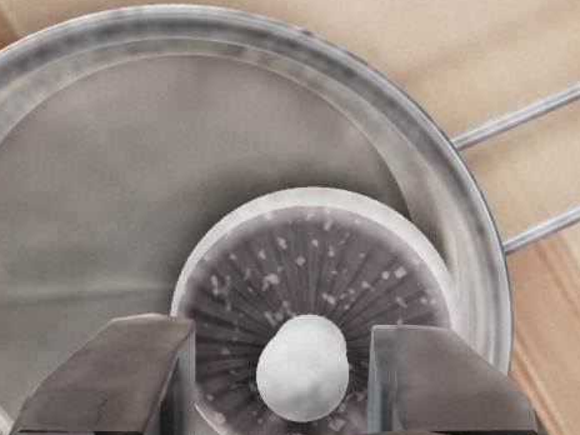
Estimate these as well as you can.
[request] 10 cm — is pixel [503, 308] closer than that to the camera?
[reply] no
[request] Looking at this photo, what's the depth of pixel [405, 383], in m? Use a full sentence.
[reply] In this image, the depth of pixel [405, 383] is roughly 0.163 m.
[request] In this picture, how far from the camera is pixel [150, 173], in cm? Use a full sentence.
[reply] The estimated depth of pixel [150, 173] from the camera is 23.6 cm.
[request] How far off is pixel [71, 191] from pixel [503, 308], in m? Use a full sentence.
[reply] The 3D distance between pixel [503, 308] and pixel [71, 191] comes to 0.073 m.
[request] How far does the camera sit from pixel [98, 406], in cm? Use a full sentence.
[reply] The depth of pixel [98, 406] is 15.2 cm.
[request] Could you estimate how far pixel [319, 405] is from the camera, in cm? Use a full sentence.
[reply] Relative to the camera, pixel [319, 405] sits at a depth of 20.2 cm.
